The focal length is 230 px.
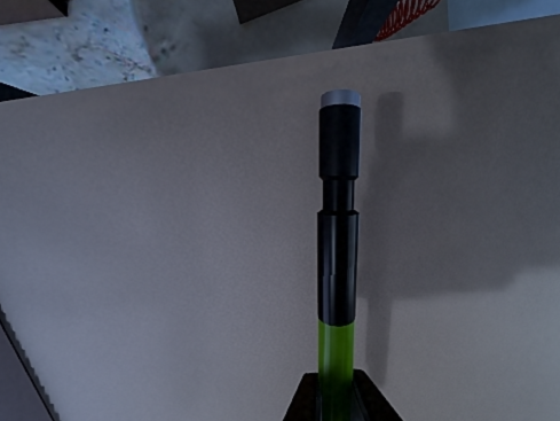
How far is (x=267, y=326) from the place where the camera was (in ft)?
0.361

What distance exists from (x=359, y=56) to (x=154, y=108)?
85mm

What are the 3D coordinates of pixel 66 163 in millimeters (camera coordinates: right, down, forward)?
(-80, -17, 104)

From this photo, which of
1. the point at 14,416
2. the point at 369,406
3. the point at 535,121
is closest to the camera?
the point at 369,406

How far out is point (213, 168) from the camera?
102 mm

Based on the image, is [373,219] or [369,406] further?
[373,219]

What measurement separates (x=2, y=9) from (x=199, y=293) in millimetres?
1169

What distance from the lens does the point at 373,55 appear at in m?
0.094

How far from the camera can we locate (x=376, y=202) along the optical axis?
0.332ft

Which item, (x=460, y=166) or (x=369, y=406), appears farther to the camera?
(x=460, y=166)

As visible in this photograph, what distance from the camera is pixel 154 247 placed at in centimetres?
10.7

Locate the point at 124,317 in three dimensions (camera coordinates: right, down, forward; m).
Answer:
(-0.068, 0.049, 0.111)

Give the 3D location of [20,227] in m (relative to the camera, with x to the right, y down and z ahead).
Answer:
(-0.100, 0.008, 0.108)

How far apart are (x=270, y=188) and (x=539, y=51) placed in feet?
0.452

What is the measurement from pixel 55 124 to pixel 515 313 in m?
0.235

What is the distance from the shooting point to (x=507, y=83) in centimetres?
9.3

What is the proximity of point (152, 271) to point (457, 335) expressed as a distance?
0.524ft

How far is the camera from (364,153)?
0.099 m

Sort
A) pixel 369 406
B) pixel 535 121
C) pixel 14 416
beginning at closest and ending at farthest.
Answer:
pixel 369 406, pixel 535 121, pixel 14 416

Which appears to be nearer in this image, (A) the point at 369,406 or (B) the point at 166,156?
(A) the point at 369,406

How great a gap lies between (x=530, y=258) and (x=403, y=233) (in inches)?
3.03

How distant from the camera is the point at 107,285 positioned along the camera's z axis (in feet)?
0.359

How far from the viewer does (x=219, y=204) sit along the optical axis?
0.340 ft
